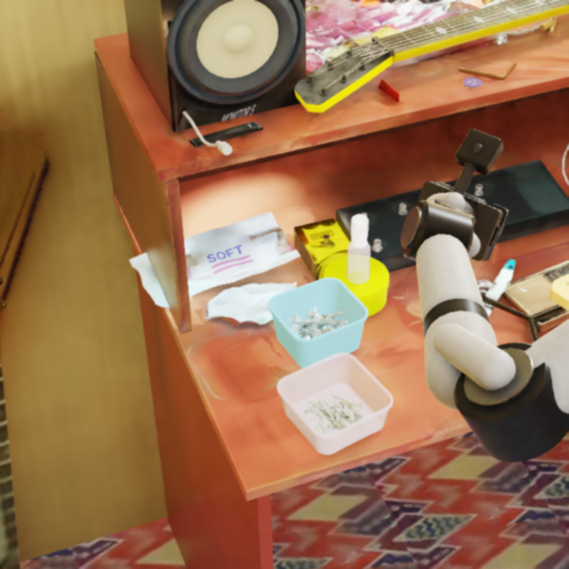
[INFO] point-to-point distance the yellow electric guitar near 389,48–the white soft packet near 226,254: 1.3 feet.
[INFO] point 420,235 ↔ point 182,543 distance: 4.1 feet.
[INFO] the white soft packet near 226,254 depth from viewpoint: 5.7 feet.
